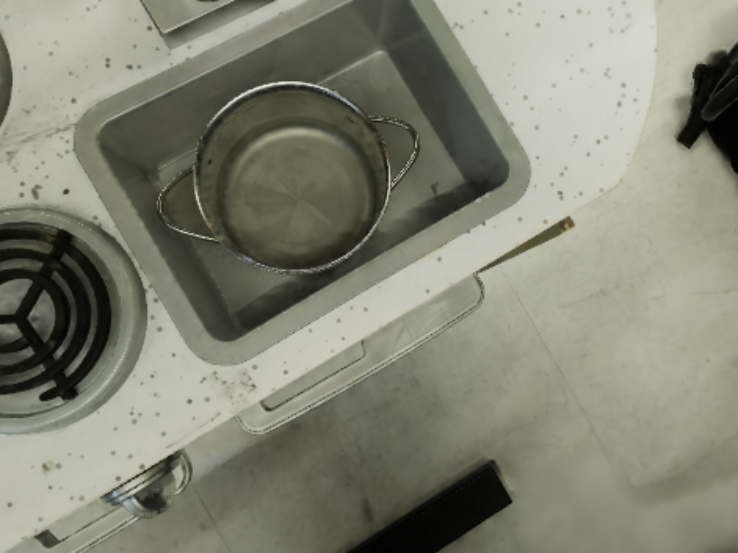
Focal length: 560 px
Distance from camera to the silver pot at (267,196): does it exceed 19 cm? Yes.
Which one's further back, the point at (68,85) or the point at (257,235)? The point at (257,235) is farther.
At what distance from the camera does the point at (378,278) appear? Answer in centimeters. The depth is 35.7 cm.
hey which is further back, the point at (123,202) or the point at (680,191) The point at (680,191) is the more distant one.
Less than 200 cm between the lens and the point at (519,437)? Yes.
